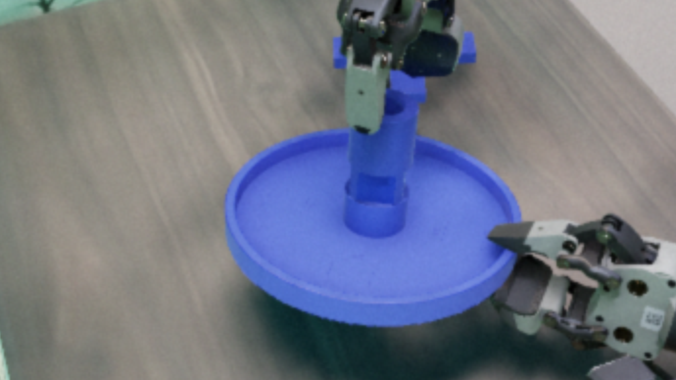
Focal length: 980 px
d(the blue round disc at <408, 281>, the surface at <285, 149>)	158 mm
lens-to-blue round disc at <408, 281> distance	617 mm
range the surface at <285, 32> to the surface at <10, 181>	294 mm
estimated 3D distance, the surface at <234, 116> to the surface at <435, 143>	237 mm
viewer distance to the surface at <285, 149>	719 mm
nearest to cam (the surface at <435, 143>|the surface at <541, 75>)	the surface at <435, 143>
